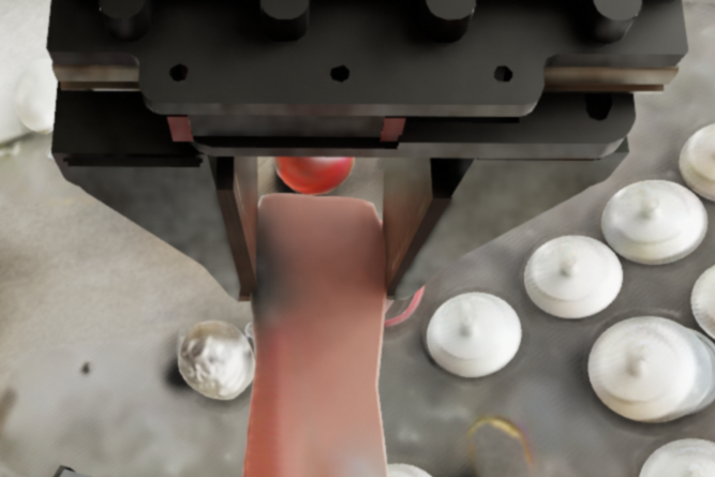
Measured against the claw, the white lid at [648, 236] lies right.
To be in line with the point at [270, 292], the fingertips should slide 0.4 centimeters left.
I need to move sideways to line up with the point at [542, 65], and the move is 3.0 centimeters right.
Compared with the fingertips, the point at [264, 21] sits off to the side by 0.5 centimeters left.
Projected onto the approach axis, the distance from the fingertips to the point at [270, 292] comes to 6.2 centimeters.
